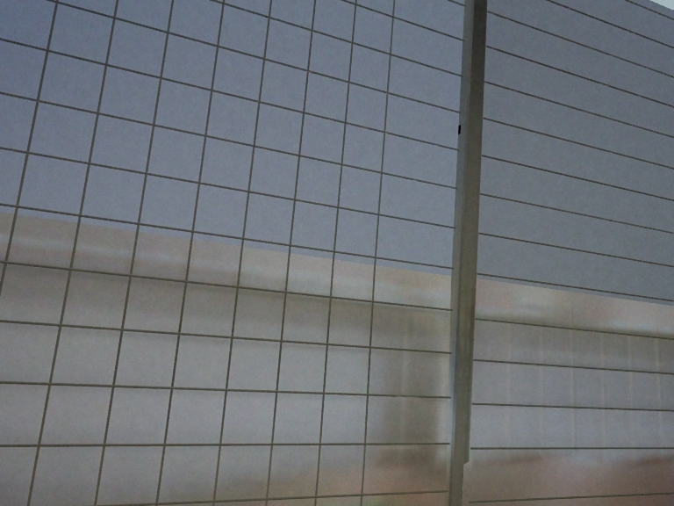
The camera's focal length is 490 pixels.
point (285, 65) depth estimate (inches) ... 28.4
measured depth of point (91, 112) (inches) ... 24.3
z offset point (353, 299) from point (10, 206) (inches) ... 5.6
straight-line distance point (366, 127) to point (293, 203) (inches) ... 6.7
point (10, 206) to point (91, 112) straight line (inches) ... 5.9
